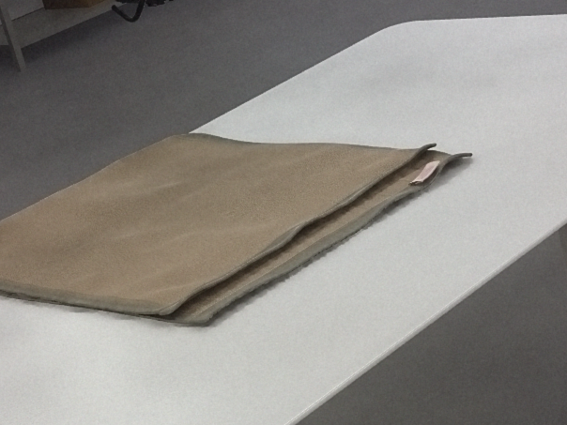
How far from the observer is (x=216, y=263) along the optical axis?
1.27 metres

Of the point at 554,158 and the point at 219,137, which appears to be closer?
the point at 554,158

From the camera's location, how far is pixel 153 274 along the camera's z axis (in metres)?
1.28

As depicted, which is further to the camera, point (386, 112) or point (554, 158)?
point (386, 112)

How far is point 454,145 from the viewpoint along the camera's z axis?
141.3 cm

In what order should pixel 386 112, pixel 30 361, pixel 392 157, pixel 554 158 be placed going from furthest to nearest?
pixel 386 112, pixel 392 157, pixel 554 158, pixel 30 361

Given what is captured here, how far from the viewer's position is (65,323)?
4.134ft

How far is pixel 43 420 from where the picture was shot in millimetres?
1094

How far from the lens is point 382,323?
1.09m

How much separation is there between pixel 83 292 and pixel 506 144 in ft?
1.29

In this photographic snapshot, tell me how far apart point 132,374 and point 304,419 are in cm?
164.8

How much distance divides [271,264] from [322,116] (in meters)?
0.40

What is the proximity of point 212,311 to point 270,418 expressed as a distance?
190 millimetres

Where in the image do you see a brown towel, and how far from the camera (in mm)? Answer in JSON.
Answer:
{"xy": [168, 265], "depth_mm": 1291}

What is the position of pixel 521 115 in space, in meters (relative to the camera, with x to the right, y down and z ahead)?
(0.221, -0.090, 1.442)

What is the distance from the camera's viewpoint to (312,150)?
58.13 inches

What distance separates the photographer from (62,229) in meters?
1.47

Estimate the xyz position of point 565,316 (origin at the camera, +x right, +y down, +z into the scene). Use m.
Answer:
(0.520, 0.192, 2.867)
